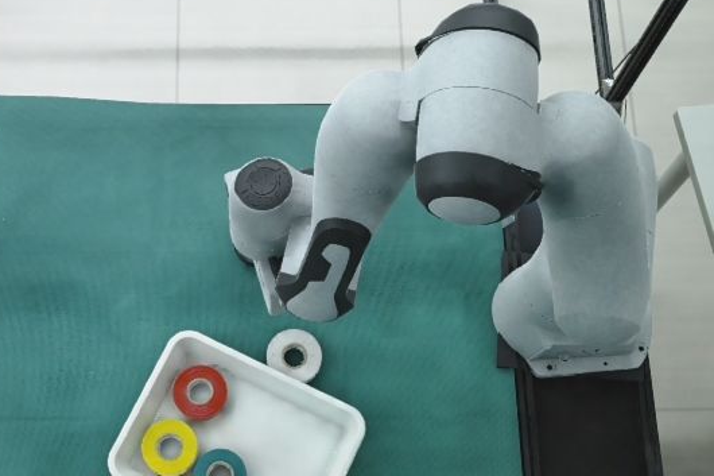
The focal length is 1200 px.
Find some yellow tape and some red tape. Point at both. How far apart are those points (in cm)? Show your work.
Yellow tape: pixel (189, 457), depth ≈ 161.0 cm
Red tape: pixel (181, 390), depth ≈ 164.3 cm
Offset across the image ≈ 8.7 cm
Depth offset = 164.3 - 161.0 = 3.3 cm
Straight-line distance = sqrt(offset across the image^2 + depth offset^2) = sqrt(8.7^2 + 3.3^2) = 9.3 cm
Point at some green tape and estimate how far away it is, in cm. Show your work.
Position in the image: (232, 457)
Edges: (196, 462), (243, 462)
Size in the image = 243 - 196 = 47 px
True size ≈ 6.3 cm
Depth = focal length * true size / size in the image = 1200 * 6.3 / 47 = 160.9 cm
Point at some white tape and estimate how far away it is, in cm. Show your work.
Position in the image: (286, 343)
Edges: (271, 341), (320, 365)
Size in the image = sqrt((320 - 271)^2 + (365 - 341)^2) = 55 px
True size ≈ 7.6 cm
Depth = focal length * true size / size in the image = 1200 * 7.6 / 55 = 165.8 cm
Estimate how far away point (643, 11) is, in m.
2.720
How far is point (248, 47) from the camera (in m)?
2.675
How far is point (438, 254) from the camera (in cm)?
173.9
